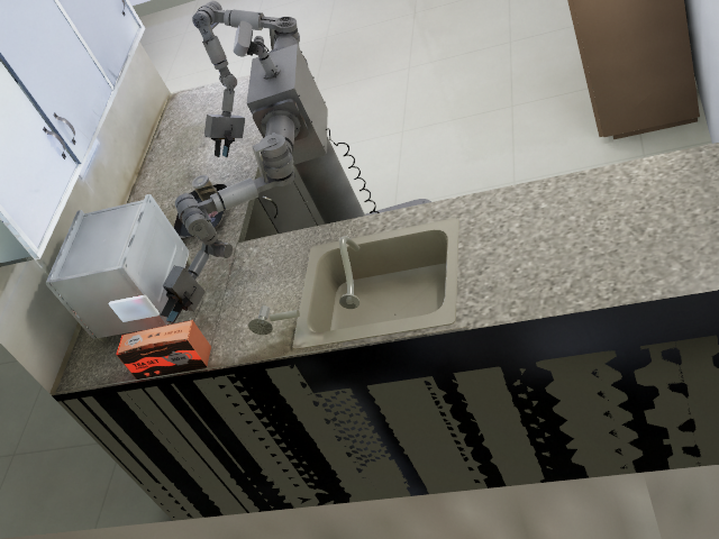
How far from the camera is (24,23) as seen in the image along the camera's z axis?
110.54 inches

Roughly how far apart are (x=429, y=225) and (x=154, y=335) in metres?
0.967

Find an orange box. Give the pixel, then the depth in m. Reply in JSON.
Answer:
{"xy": [161, 364], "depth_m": 3.026}

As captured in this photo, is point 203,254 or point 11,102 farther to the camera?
point 203,254

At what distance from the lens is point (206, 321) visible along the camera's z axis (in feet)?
10.426

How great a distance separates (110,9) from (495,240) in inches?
63.17

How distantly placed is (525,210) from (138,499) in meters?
2.070

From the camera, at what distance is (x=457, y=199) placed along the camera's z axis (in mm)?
3152

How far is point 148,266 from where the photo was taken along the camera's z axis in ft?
10.279

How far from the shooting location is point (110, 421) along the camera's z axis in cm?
328.0

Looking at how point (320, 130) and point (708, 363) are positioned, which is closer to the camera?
point (708, 363)

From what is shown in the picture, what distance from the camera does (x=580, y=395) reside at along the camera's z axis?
2.916m

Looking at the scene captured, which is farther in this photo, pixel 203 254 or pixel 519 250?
pixel 203 254

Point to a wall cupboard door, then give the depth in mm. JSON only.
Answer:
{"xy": [100, 26], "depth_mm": 3235}

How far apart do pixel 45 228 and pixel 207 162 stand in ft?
3.959

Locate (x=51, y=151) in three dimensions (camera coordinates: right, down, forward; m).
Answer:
(-0.936, -0.360, 2.835)

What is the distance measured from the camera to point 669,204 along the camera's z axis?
2.795 metres

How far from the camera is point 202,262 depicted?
10.345 feet

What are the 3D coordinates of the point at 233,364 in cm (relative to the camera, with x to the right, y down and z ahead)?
(-40.2, 30.2, 296.9)
